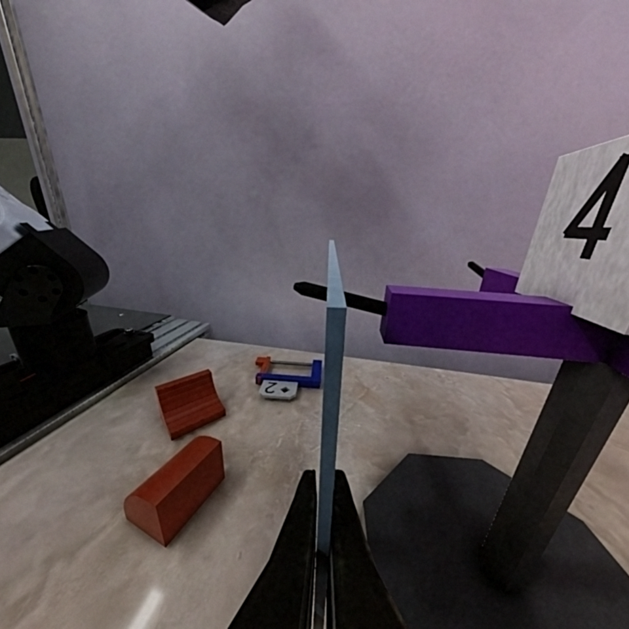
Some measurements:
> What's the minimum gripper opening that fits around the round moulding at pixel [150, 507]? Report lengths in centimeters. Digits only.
4.3
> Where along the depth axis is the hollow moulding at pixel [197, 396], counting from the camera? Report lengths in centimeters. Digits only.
27.5
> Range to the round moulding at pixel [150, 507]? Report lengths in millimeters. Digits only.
155
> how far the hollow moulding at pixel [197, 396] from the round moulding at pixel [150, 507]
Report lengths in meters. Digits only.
0.126
